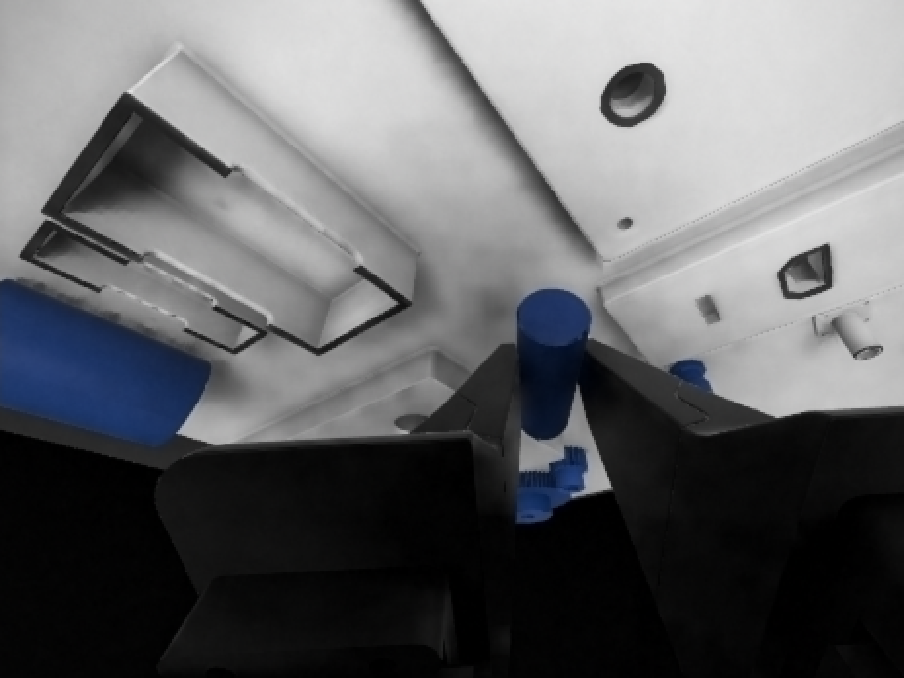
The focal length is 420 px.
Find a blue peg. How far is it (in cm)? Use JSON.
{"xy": [553, 364], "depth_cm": 9.2}
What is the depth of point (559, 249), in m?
0.12
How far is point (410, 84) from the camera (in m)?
0.09
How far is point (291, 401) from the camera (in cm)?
18.9
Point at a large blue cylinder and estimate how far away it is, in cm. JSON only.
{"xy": [114, 391], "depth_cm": 12.7}
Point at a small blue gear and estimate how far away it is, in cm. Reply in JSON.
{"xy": [569, 477], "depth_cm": 23.4}
